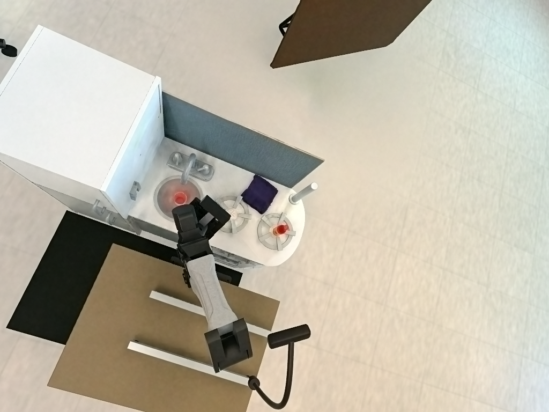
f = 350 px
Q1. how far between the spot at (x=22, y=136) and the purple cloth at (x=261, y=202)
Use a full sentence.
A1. The straight-line distance between the spot at (x=22, y=136) and the purple cloth at (x=261, y=202) is 71.8cm.

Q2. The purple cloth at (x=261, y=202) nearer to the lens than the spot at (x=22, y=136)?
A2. no

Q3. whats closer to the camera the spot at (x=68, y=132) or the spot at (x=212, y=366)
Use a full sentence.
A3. Of the two, the spot at (x=68, y=132) and the spot at (x=212, y=366), the one nearest the camera is the spot at (x=68, y=132).

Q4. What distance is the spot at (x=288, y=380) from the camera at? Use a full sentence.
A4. Along the camera's viewing axis, the spot at (x=288, y=380) is 70.1cm out.

